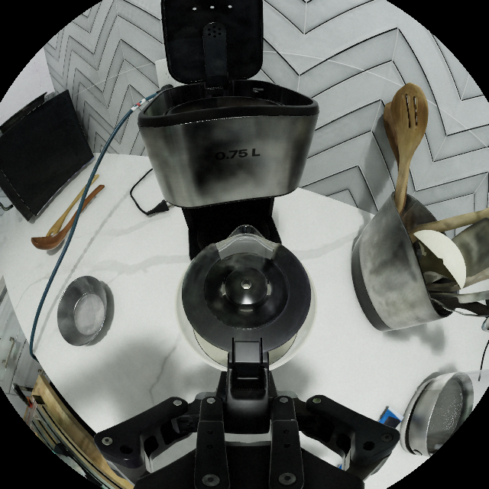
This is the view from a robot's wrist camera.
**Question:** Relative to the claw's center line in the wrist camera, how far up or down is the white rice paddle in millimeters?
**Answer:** Jog 91 mm up.

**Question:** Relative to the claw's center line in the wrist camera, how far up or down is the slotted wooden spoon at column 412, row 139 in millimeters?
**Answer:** Jog 252 mm up.

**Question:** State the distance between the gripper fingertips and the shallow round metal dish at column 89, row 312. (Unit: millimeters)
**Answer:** approx 310 mm

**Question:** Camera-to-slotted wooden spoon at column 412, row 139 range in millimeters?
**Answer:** Maybe 167 mm.

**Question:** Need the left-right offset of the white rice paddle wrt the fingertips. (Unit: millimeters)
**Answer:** I'd say 264 mm right.

